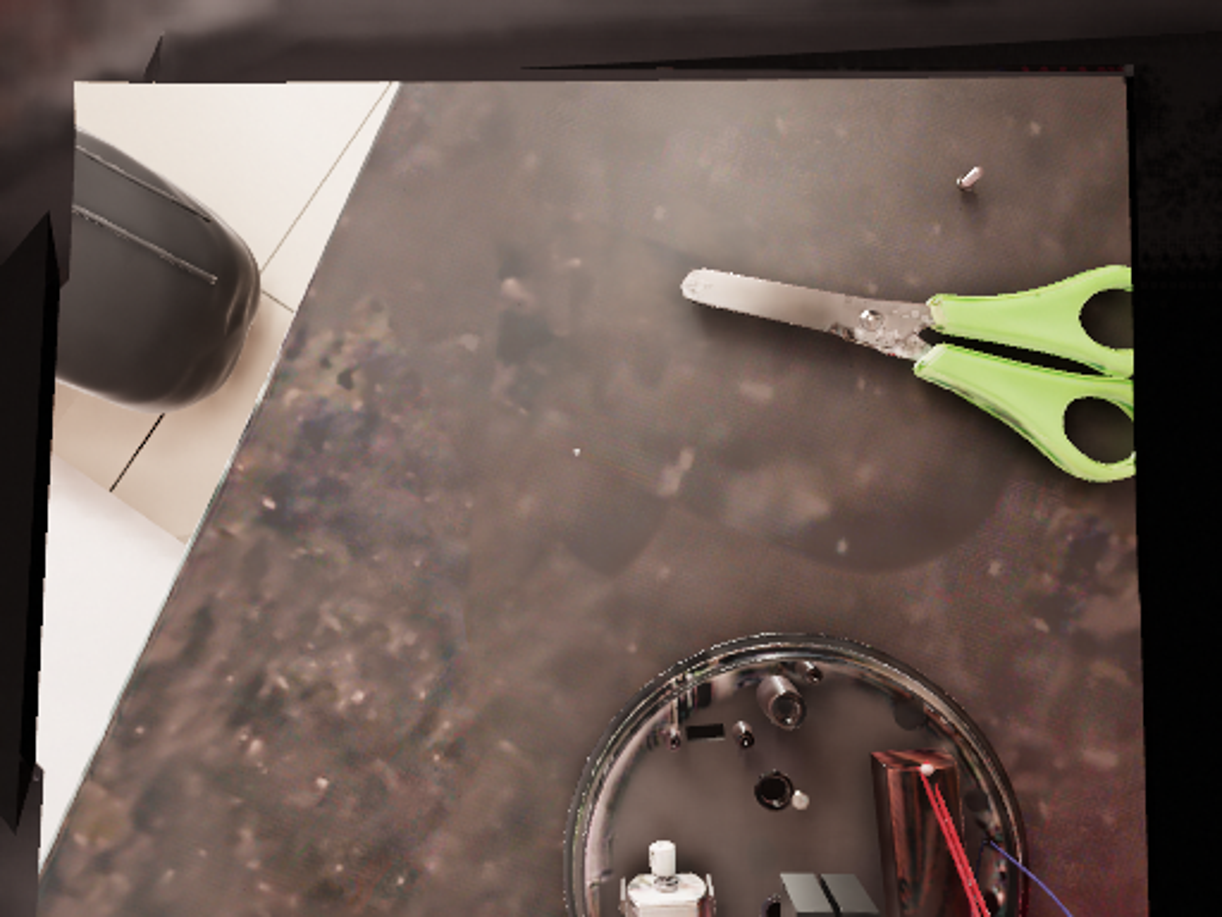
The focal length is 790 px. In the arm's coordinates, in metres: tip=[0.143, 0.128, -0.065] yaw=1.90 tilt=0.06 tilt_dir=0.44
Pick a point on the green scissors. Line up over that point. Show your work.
Green scissors: pixel (1032, 409)
Going straight down, the gripper lands at: (799, 873)
Gap right in the image: about 0.062 m
Gap up in the image: about 0.118 m
Image right, in the arm's axes = (cos(yaw), sin(yaw)) = (cos(1.90), sin(1.90)) = (-0.323, 0.946)
Image up, in the arm's axes = (-sin(yaw), cos(yaw)) = (-0.946, -0.323)
Move = gap right * image right + gap up * image up = 0.062 * (-0.323, 0.946) + 0.118 * (-0.946, -0.323) = (-0.132, 0.021) m
Target = tip + move = (0.143, 0.128) + (-0.132, 0.021) = (0.011, 0.149) m
Distance to move = sqrt((-0.132)^2 + 0.021^2) = 0.134 m
Lined up before moving (within 0.02 m)? 0.134 >= 0.02, so no
